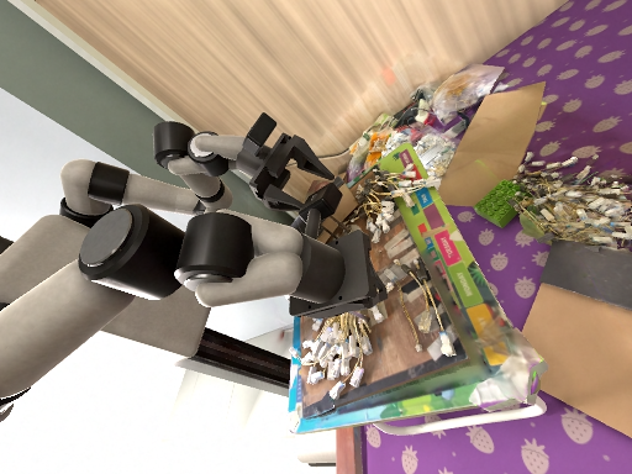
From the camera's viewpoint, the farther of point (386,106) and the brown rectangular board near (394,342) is point (386,106).
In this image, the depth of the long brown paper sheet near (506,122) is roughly 81.0 centimetres.
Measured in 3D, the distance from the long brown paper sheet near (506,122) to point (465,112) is 19.3 centimetres.
